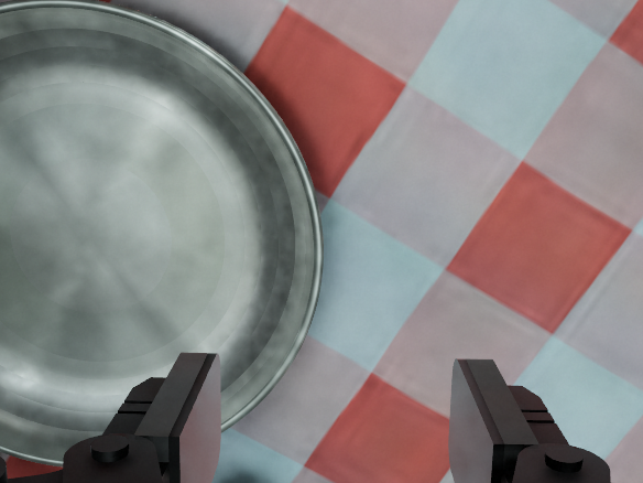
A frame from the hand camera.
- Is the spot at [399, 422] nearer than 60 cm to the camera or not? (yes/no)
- Yes.
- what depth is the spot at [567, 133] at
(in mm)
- About 239 mm.
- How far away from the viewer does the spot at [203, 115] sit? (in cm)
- About 23.6 cm.
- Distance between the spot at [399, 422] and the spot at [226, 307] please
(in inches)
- About 2.7 in.
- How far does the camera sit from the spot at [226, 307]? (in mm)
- About 253 mm.
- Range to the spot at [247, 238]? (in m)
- About 0.247 m.
